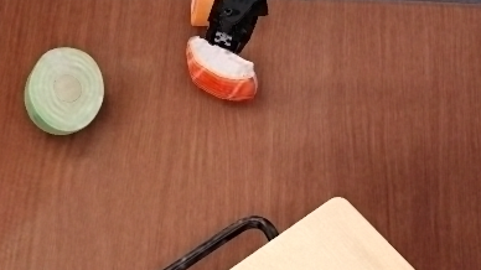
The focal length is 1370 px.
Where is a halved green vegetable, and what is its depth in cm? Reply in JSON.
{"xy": [48, 98], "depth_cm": 90.6}
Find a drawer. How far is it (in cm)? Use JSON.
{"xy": [203, 247], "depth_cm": 84.8}
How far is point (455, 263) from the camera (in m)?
0.893
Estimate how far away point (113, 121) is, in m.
0.941
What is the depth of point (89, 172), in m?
0.920
